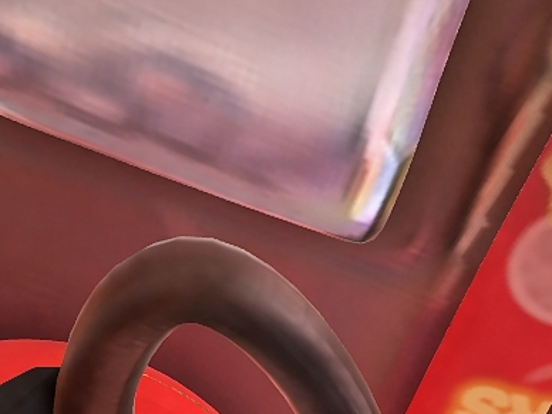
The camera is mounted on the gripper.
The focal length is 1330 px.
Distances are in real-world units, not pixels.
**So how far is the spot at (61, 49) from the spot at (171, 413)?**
64 mm.

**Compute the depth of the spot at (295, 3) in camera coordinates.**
183 mm.

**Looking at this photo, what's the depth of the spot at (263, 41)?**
187 mm.

